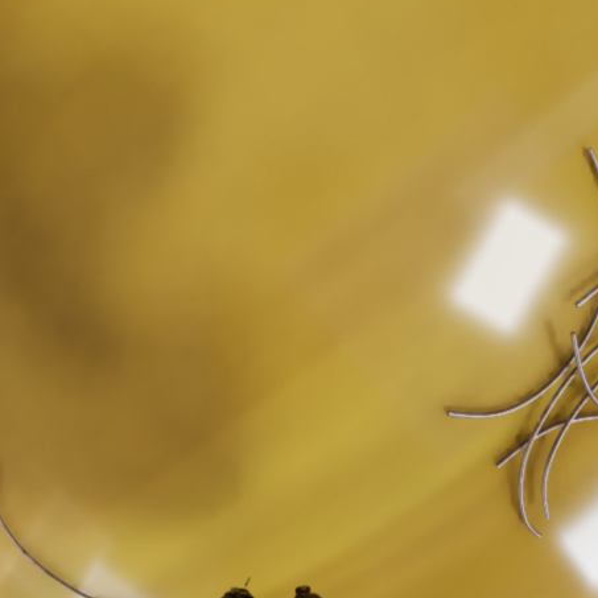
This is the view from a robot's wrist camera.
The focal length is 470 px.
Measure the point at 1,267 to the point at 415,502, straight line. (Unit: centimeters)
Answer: 13.1 centimeters
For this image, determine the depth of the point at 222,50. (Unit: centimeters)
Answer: 9.5 centimeters
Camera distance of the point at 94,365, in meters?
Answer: 0.114 meters
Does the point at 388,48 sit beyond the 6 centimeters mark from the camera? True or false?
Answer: true
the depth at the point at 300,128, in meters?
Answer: 0.099 meters
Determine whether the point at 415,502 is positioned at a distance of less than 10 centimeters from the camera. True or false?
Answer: false
